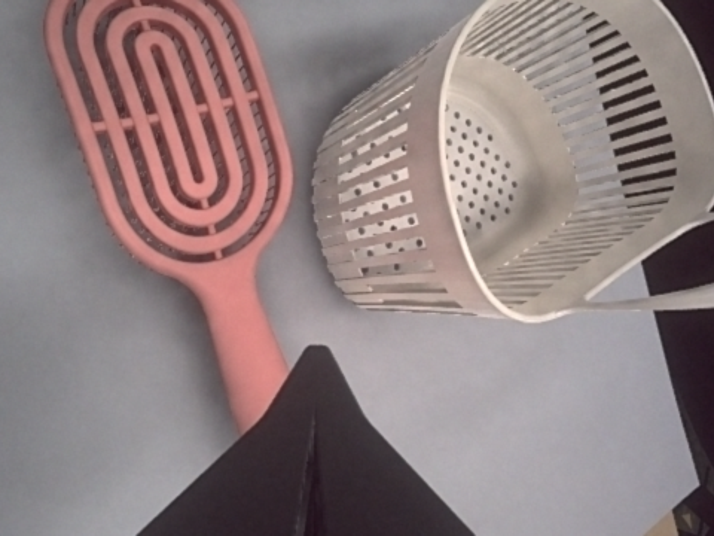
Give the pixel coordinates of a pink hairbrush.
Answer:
(255, 372)

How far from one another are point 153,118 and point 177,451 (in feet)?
0.431

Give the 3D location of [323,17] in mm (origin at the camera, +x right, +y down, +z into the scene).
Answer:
(-17, -123, 277)

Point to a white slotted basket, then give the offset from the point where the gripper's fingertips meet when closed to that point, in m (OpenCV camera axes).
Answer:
(534, 244), offset (0.098, -0.033, 0.176)

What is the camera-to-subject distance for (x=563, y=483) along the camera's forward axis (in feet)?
1.120

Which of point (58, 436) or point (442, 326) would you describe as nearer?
point (58, 436)

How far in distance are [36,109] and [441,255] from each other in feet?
0.526

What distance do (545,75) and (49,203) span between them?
239 mm

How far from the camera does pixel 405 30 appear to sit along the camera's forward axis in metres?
0.303

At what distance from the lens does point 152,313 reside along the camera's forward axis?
0.737ft

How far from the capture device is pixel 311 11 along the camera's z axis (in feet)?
0.898

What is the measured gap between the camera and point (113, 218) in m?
0.184

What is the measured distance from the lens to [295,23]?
26.8 centimetres

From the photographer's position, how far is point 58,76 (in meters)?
0.177

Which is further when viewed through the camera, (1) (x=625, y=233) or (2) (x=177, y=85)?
(1) (x=625, y=233)

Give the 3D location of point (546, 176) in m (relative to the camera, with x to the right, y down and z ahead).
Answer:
(0.107, -0.052, 0.330)

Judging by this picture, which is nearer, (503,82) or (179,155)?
(179,155)

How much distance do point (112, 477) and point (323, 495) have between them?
18.4 cm

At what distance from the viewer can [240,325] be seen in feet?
0.705
